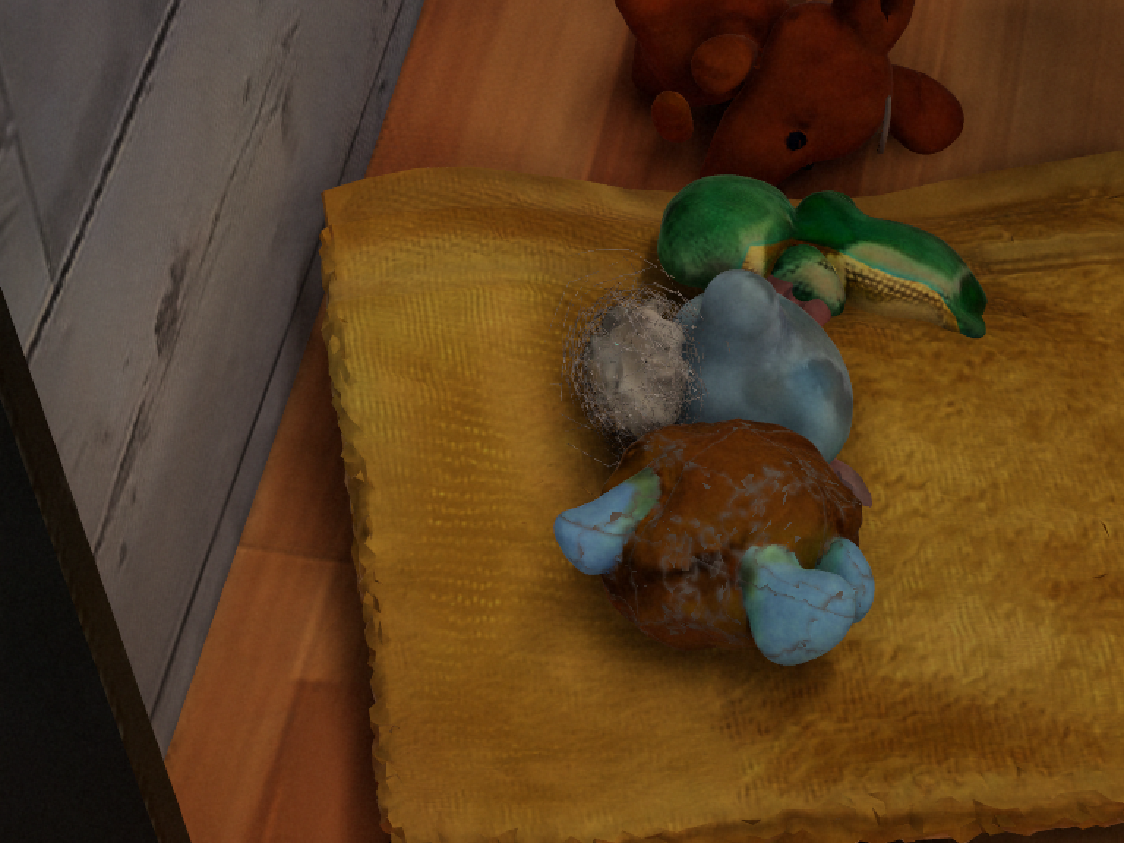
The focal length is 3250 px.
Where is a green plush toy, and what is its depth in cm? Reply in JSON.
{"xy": [924, 270], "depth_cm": 65.2}
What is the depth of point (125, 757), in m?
0.466
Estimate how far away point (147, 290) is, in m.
0.594
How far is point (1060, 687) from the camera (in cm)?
60.1
